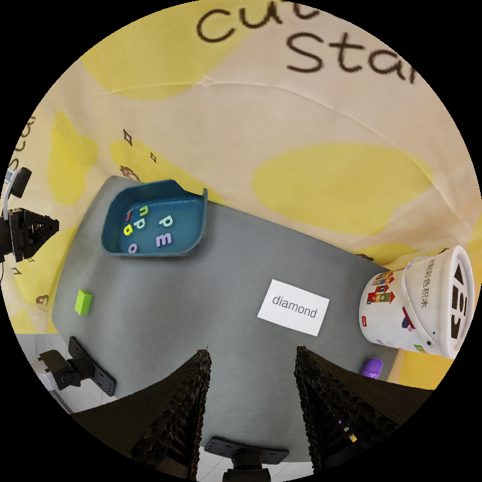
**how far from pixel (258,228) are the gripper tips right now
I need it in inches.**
About 11.7 inches.

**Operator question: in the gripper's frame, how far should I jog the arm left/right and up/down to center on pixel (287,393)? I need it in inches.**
3.5 inches to the right; 10.7 inches down.

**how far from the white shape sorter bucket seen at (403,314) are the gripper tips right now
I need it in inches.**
About 10.7 inches.

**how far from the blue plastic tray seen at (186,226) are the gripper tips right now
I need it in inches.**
About 12.7 inches.

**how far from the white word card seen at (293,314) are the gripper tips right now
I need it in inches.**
About 10.0 inches.

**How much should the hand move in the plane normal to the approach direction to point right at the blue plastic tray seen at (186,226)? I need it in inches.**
5.0 inches to the left; 2.3 inches up.

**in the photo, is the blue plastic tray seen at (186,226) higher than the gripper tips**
Yes.

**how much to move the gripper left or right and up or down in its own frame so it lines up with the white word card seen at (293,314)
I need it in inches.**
3.7 inches to the right; 4.2 inches down.

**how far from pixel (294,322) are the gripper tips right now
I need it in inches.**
About 10.0 inches.

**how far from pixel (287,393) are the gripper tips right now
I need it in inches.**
About 12.3 inches.

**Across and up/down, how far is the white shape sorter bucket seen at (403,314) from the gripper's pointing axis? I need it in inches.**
9.9 inches to the right; 2.6 inches down.

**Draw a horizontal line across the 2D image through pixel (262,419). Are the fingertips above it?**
Yes.

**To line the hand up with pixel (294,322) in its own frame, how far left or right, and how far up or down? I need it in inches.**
3.8 inches to the right; 4.8 inches down.

